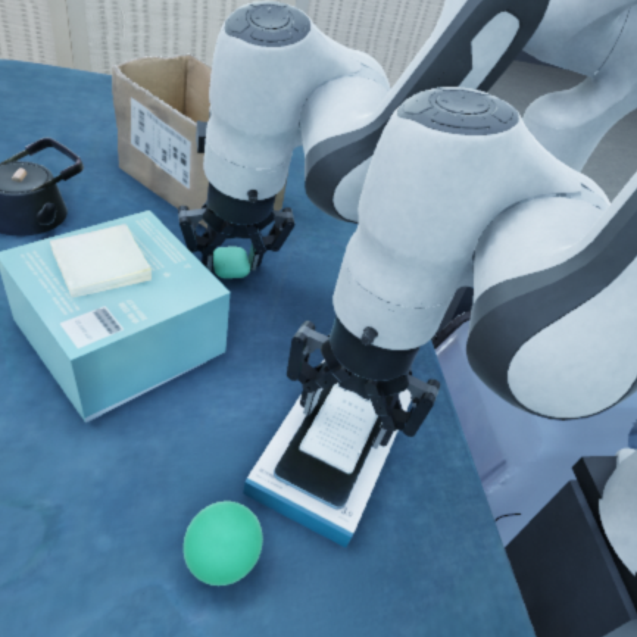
Between the white usb hub box located at (271, 497) and the black kettle located at (36, 215), which is nearer the lens? Answer: white usb hub box
distance camera the green ball located at (230, 530)
(Unit: centimetres) Answer: 43.8
What's the distance from my viewpoint to pixel (550, 383) (centimetres)? Answer: 27.0
Judging from the image, how far is the black kettle located at (36, 215) from pixel (239, 174) (centimetres)? Answer: 32.0
I want to know how far pixel (461, 191) is from the green ball located at (230, 530). (Unit: centimetres) Answer: 31.1
